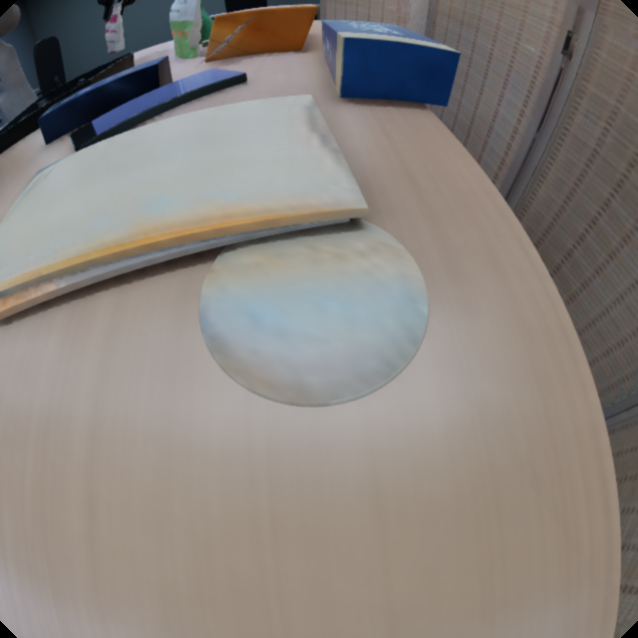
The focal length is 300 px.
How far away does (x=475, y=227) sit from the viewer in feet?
0.351

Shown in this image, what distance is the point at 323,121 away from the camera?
0.134 metres

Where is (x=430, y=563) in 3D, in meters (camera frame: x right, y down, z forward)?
(0.027, 0.058, 0.052)

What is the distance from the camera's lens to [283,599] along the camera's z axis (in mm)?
49

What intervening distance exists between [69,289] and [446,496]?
5.54 inches

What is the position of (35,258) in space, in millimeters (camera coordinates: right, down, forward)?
(-124, -26, 89)

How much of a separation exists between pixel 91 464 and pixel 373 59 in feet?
0.832

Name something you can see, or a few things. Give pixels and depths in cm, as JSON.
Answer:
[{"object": "round pale disc", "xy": [280, 308], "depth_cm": 8.5}, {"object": "white book", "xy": [252, 194], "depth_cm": 9.9}]

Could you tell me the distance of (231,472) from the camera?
65 millimetres

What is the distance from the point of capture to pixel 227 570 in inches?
2.04

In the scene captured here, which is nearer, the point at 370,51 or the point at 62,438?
the point at 62,438

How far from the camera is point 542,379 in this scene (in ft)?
0.246

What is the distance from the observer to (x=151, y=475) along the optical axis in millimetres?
63

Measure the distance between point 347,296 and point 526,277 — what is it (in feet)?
0.233

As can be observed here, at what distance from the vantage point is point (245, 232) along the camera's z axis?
3.74 inches

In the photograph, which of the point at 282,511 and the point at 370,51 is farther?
the point at 370,51

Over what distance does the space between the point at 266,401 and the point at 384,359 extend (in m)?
0.032

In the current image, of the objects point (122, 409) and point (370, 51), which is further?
point (370, 51)
